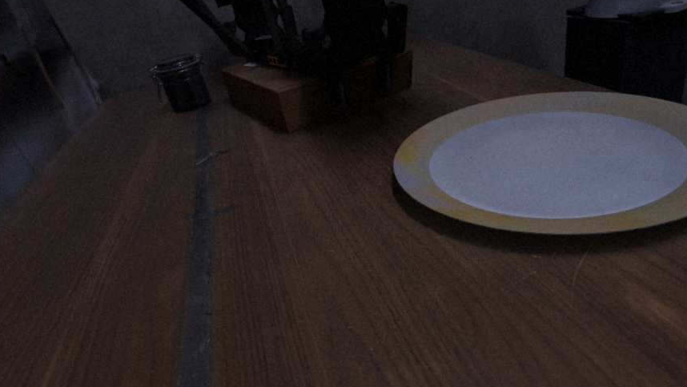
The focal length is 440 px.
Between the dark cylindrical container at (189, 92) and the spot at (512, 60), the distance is 97.3 centimetres.
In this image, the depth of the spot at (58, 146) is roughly 78.2 centimetres.
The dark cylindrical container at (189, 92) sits 79.5 centimetres from the camera.
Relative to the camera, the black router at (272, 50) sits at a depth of 66.6 centimetres.
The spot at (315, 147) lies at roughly 53.2 centimetres from the camera.
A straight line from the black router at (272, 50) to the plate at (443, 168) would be 37.6 centimetres long.
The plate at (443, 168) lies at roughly 41.2 centimetres from the camera.
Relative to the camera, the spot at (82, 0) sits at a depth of 102.0 centimetres.
